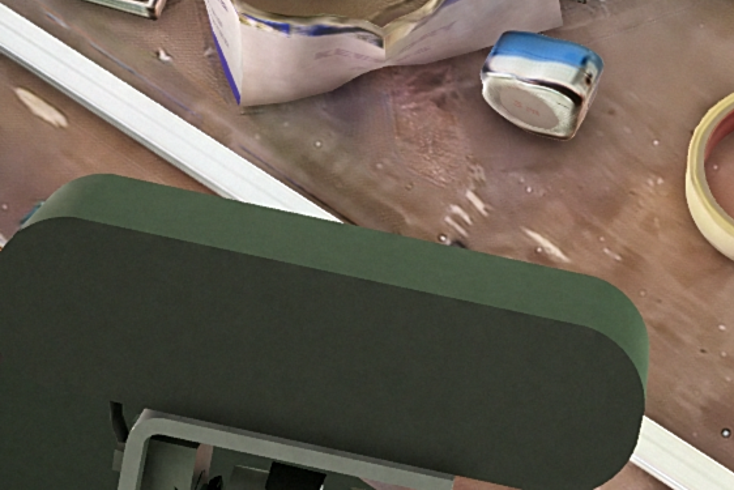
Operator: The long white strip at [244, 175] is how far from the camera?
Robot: 1.36 m.
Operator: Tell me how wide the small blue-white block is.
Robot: 0.06 m.
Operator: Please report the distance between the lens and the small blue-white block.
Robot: 1.34 m.
